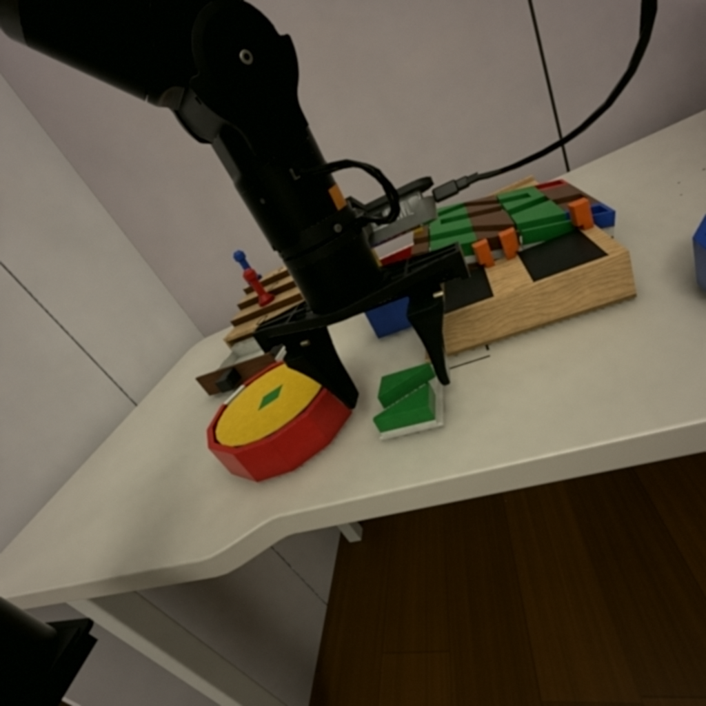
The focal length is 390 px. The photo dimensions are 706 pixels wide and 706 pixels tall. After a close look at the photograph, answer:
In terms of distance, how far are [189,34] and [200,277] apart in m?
0.740

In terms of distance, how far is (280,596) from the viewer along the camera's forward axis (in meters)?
0.902

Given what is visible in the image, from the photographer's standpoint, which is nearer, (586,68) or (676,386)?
(676,386)

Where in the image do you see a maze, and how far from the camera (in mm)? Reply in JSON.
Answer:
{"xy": [518, 291], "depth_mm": 323}

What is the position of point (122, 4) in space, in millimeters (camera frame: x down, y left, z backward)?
(-150, 99, -167)

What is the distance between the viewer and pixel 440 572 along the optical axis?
38.31 inches

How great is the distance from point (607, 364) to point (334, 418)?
216mm

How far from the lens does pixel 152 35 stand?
175 millimetres

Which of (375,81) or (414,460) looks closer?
(414,460)

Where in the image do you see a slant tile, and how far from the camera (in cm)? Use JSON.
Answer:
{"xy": [405, 389], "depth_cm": 33.3}

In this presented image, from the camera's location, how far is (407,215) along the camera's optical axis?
0.302m

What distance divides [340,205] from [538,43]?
588 mm

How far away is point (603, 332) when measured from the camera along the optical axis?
29.8 centimetres

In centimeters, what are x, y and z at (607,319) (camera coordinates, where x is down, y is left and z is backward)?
(-2.7, -20.1, -30.8)

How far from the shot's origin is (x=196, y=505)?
1.212 feet

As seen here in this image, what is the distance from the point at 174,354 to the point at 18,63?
579mm

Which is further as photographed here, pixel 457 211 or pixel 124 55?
pixel 457 211

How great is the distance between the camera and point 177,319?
89.7 cm

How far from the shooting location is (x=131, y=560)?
1.141 feet
